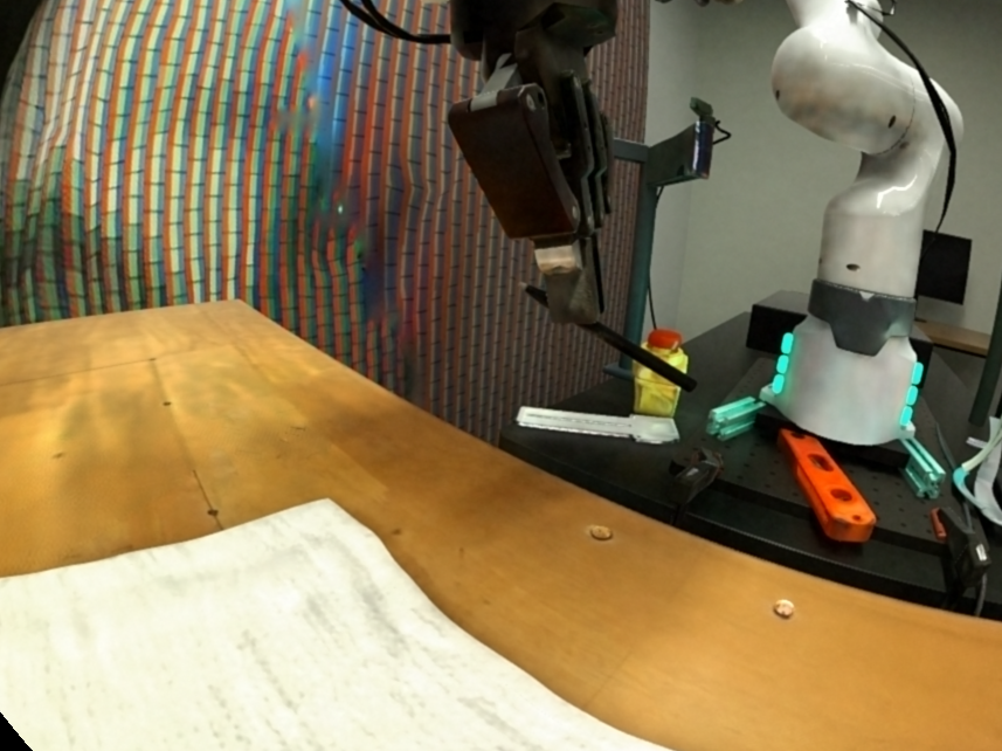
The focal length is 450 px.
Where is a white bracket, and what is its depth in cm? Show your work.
Position in the image: (624, 426)
Edges: (514, 416), (678, 432)
Apparent span = √((678 − 514)² + (432 − 416)²) = 165 px
Actual span ≈ 17.1 cm
Depth = focal length × actual span / apparent span = 450 × 17.1 / 165 = 46.6 cm
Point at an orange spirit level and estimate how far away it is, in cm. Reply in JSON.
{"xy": [817, 467], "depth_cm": 32.4}
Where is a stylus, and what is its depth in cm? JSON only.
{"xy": [617, 338], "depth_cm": 20.2}
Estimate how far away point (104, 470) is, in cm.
14.3
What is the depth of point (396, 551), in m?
0.15
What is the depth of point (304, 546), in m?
0.14
